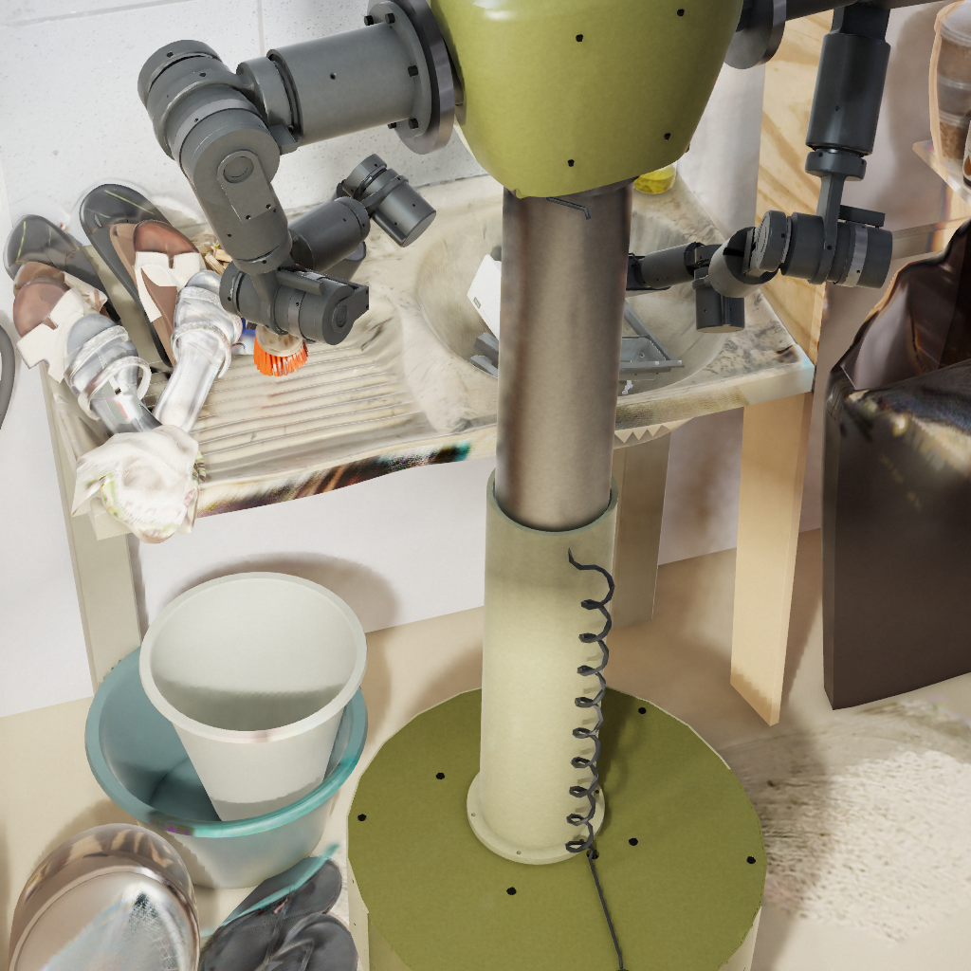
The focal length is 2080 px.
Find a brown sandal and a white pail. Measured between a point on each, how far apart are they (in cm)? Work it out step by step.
Brown sandal: pixel (46, 304), depth ≈ 270.6 cm
White pail: pixel (246, 653), depth ≈ 326.6 cm
Difference across the image ≈ 53.7 cm
Depth difference = 326.6 - 270.6 = 56.0 cm
Straight-line distance = √(difference across the image² + depth difference²) = √(53.7² + 56.0²) = 77.6 cm
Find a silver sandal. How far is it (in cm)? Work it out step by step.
Pixel: (110, 365)
Edges: (76, 397), (142, 358)
Size in pixels = √((142 - 76)² + (397 - 358)²) = 77 px
Actual size ≈ 9.6 cm
Depth = focal length · actual size / size in pixels = 2080 · 9.6 / 77 = 259.3 cm
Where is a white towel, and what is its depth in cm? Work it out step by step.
Pixel: (142, 479)
Edges: (76, 462), (199, 494)
Size in pixels = √((199 - 76)² + (494 - 462)²) = 127 px
Actual size ≈ 15.5 cm
Depth = focal length · actual size / size in pixels = 2080 · 15.5 / 127 = 253.9 cm
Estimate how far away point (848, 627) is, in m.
3.31
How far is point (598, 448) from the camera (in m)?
2.36
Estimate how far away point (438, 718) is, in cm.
299.9
